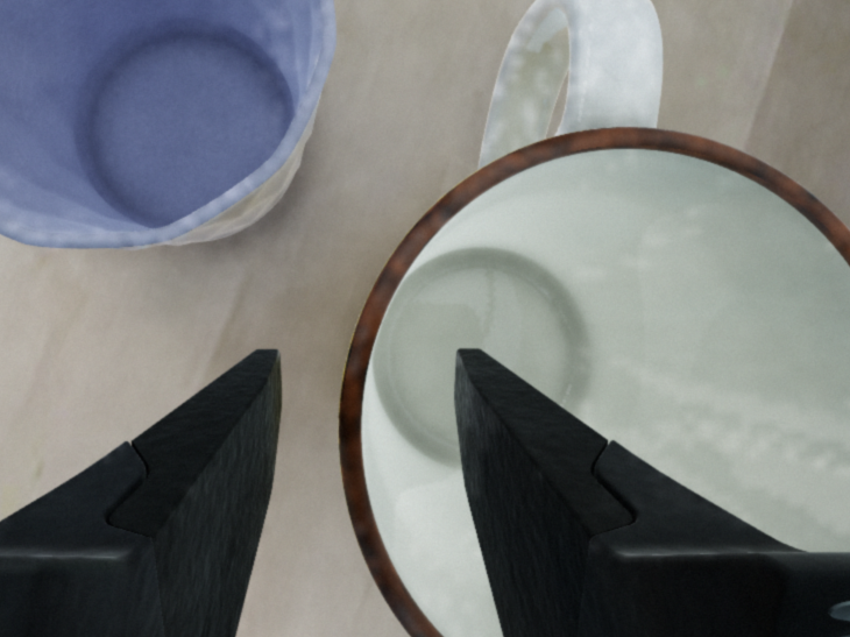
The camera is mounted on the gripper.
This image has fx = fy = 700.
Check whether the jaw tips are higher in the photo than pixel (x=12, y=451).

yep

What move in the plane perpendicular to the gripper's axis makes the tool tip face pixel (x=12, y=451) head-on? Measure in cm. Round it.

left: 11, then down: 7

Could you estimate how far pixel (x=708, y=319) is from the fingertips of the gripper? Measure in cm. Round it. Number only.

9

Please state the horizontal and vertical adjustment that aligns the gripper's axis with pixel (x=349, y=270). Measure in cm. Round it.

left: 1, then down: 3

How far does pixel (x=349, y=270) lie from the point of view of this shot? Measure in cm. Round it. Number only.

22

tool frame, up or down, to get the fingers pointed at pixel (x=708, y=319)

down

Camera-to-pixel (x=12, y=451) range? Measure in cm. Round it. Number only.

21

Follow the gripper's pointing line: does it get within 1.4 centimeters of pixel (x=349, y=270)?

nope

